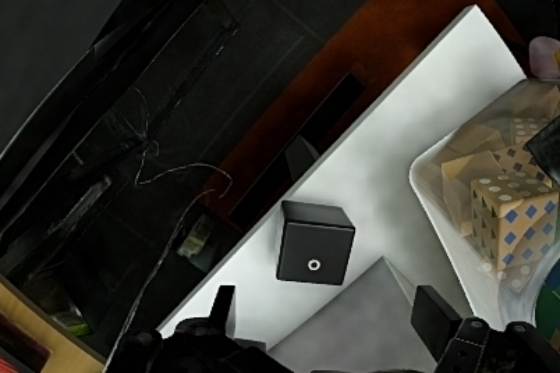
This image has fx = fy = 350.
the wooden puzzle cube seen at (x=499, y=198) distance along gripper axis (inches): 2.1
left-right and up-down from the tool axis to the wooden puzzle cube seen at (x=499, y=198) (inches): 5.4 right, 1.6 up
the point at (x=45, y=9) horizontal offset from tool tip (inches): 10.3 left
the point at (x=300, y=252) distance from fingertips (inches): 7.7
the point at (x=45, y=9) vertical offset from gripper line, end-effector frame (inches): 8.9 up
